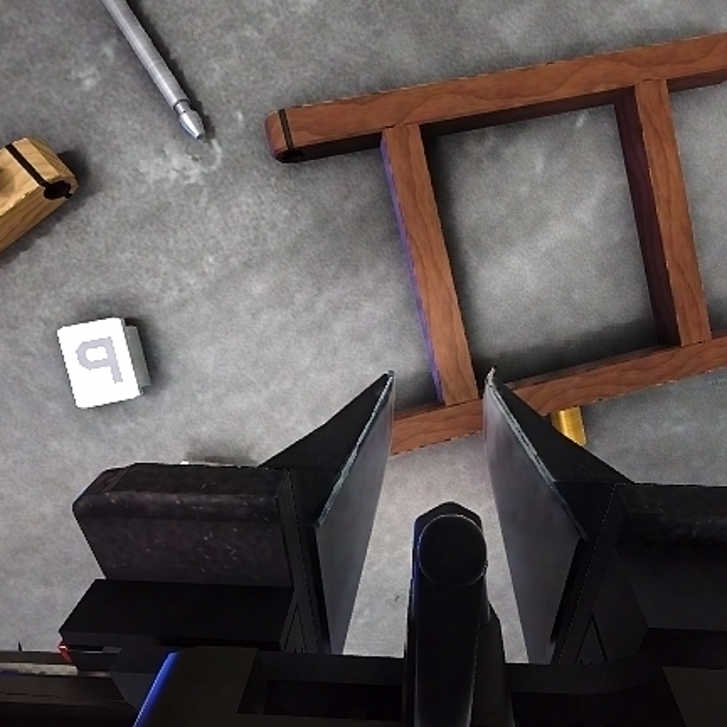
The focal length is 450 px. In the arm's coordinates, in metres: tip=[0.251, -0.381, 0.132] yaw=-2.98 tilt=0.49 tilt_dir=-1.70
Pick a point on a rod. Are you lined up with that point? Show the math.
Rod: at (150, 54)
Where the gripper would land: (416, 375)
Offset right in the image ≈ -0.101 m
Offset up in the image ≈ 0.116 m
Image right, in the arm's axes = (cos(yaw), sin(yaw)) = (cos(-2.98), sin(-2.98)) = (-0.987, -0.161)
Image up, in the arm's axes = (-sin(yaw), cos(yaw)) = (0.161, -0.987)
Move = offset right × image right + offset up × image up = -0.101 × (-0.987, -0.161) + 0.116 × (0.161, -0.987) = (0.118, -0.098) m
Target = tip + move = (0.251, -0.381) + (0.118, -0.098) = (0.369, -0.479) m
Length of the move = √(0.118² + (-0.098)²) = 0.153 m
Lined up (within 0.02 m)? 0.153 ≥ 0.02, so no
